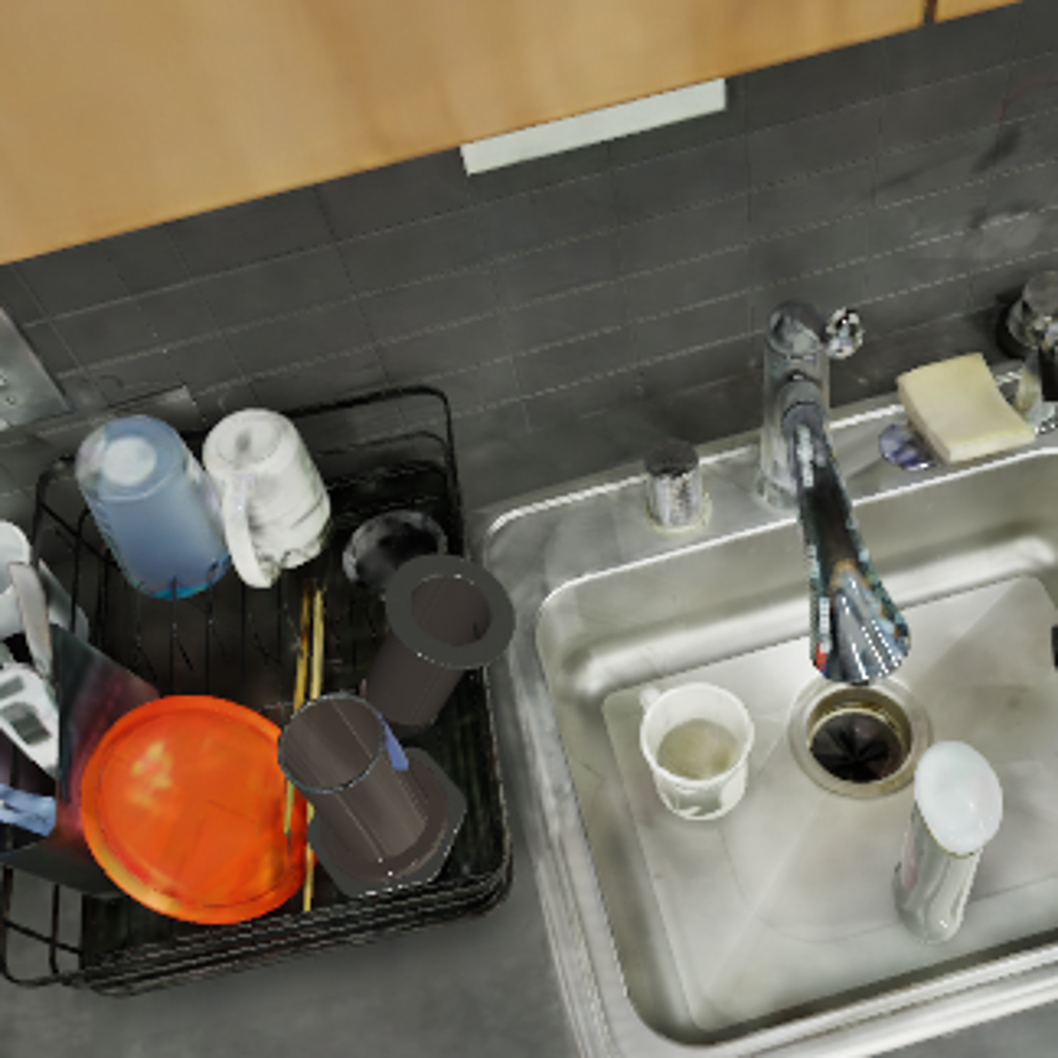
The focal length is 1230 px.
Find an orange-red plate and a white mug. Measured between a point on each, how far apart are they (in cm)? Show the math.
Orange-red plate: pixel (210, 791), depth ≈ 80.2 cm
White mug: pixel (282, 514), depth ≈ 88.2 cm
Difference across the image ≈ 19.0 cm
Depth difference = 88.2 - 80.2 = 8.0 cm
Straight-line distance = sqrt(difference across the image^2 + depth difference^2) = sqrt(19.0^2 + 8.0^2) = 20.6 cm
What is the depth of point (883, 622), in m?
0.697
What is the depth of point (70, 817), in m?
0.729
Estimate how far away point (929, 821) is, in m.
0.746
